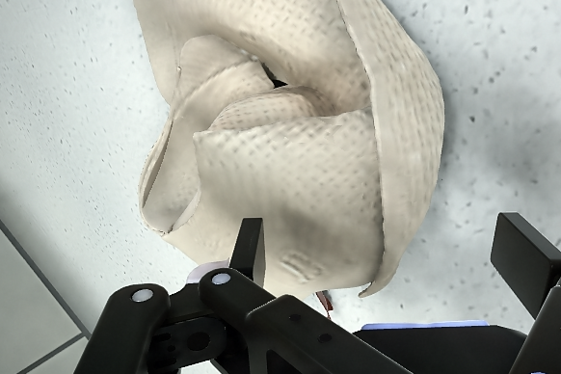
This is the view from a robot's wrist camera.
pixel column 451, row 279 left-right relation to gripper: right
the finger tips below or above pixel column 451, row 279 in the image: above
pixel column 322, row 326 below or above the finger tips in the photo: below
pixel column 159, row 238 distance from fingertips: 24.1cm
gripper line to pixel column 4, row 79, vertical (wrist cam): up 2.2cm
